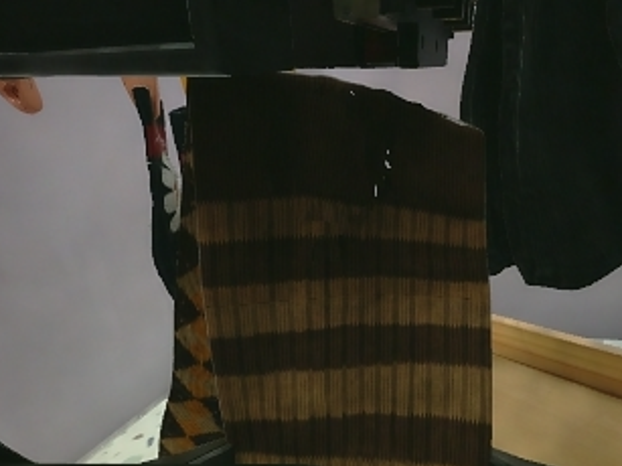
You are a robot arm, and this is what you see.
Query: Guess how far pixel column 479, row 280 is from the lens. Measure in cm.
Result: It's 9.6 centimeters away.
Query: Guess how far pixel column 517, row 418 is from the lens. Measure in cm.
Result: It's 39.6 centimeters away.
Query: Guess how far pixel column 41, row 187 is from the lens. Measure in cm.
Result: It's 46.2 centimeters away.
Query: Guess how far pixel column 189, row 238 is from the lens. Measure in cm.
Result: It's 20.8 centimeters away.
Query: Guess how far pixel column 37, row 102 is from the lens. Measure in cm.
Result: It's 30.9 centimeters away.
